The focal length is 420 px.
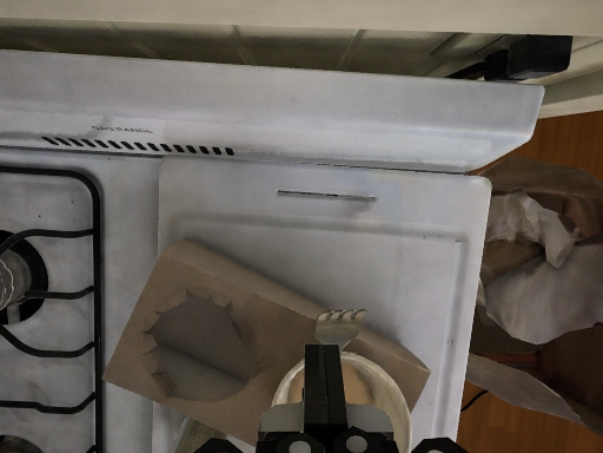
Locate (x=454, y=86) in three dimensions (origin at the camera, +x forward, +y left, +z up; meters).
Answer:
(0.288, -0.105, 0.096)

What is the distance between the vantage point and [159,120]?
0.297 m

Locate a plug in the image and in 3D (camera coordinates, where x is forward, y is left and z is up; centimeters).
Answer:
(549, 50), at (23.7, -14.1, 10.0)

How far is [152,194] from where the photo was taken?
40.0cm

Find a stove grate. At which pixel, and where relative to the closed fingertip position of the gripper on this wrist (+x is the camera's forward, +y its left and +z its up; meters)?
(21, 347), offset (0.241, 0.268, -0.064)

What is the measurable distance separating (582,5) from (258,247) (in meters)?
0.271

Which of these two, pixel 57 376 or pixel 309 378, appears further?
pixel 57 376

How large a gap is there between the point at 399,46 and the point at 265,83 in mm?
108

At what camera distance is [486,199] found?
1.192 ft

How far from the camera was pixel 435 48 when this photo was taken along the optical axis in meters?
0.317

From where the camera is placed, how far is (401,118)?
29.2 centimetres

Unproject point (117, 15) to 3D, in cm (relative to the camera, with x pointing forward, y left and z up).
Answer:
(19.5, 8.6, 9.8)

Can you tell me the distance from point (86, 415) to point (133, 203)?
0.249 metres

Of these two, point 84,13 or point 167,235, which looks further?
point 167,235

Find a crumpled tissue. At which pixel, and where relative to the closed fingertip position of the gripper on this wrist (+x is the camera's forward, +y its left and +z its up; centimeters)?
[507,211], offset (44.5, -28.5, 7.0)

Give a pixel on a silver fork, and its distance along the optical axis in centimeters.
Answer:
(335, 333), 25.2 centimeters

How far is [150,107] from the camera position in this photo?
289 mm

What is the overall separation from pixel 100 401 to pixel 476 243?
40.2cm

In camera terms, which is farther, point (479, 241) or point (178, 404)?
point (479, 241)

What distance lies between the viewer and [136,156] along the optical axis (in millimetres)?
396

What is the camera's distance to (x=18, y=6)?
0.608 feet
